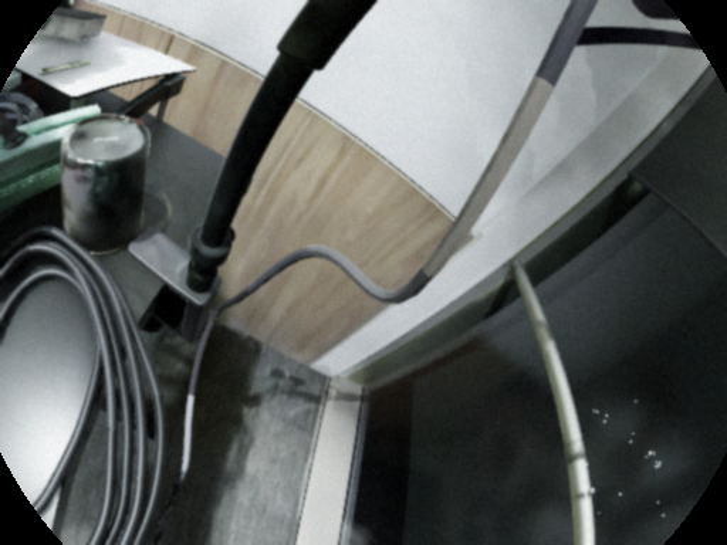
1. Compare the depth of the metal container at 100,178 and the spot at 625,125; which is closer to the camera?
metal container at 100,178
2. i need the depth for the spot at 236,264
I need it in millimeters.
828
3. Please tell me the depth of the spot at 168,456 as seen from the camera. I need it in millimeters.
604
4. farther from camera: the spot at 335,303 or the spot at 354,412?
spot at 354,412
